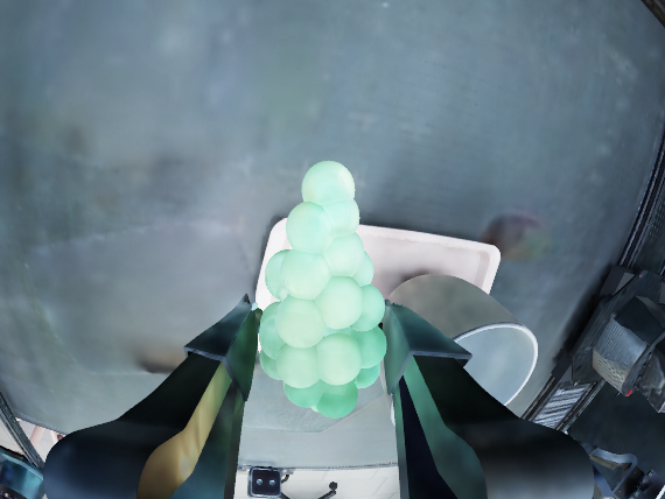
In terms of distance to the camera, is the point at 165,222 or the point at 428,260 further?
the point at 428,260

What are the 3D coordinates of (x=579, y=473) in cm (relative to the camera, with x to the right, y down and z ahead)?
(3.6, 3.2, 3.3)

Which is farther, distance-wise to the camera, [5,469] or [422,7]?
[5,469]

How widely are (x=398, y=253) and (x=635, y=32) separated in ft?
1.267

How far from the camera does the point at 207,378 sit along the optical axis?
0.068 meters

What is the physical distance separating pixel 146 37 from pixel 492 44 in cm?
26.6

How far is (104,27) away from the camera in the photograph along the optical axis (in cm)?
17.5

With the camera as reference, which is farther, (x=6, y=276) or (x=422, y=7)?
(x=6, y=276)

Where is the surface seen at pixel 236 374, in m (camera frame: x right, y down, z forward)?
(-0.025, 0.033, 0.083)

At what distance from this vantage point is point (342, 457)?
1.429ft

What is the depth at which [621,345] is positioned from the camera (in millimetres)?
324

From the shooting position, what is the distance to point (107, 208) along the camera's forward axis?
0.236 m

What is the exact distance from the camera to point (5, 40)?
15.1cm

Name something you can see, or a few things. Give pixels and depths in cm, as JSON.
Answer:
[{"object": "green grapes", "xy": [298, 343], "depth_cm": 8.6}]

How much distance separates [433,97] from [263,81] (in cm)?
12.8

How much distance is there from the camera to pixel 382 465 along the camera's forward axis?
0.469 m

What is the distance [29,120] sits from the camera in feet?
0.621

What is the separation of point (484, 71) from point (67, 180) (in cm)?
35.3
